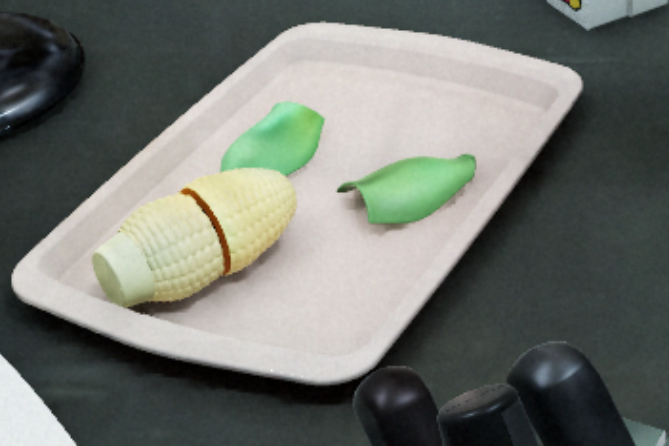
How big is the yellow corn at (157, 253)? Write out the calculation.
True size ≈ 4.5 cm
Edge pixels: (99, 283), (213, 226)
Size in pixels = √((213 − 99)² + (283 − 226)²) = 127 px
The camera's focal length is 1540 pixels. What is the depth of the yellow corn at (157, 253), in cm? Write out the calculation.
Depth = focal length × true size ÷ size in pixels = 1540 × 4.5 ÷ 127 = 54.6 cm
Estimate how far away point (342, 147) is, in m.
0.640
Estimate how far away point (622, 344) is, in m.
0.532
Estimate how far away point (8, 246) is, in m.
0.594
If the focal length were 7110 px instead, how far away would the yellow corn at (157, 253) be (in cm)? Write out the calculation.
Depth = focal length × true size ÷ size in pixels = 7110 × 4.5 ÷ 127 = 251.9 cm
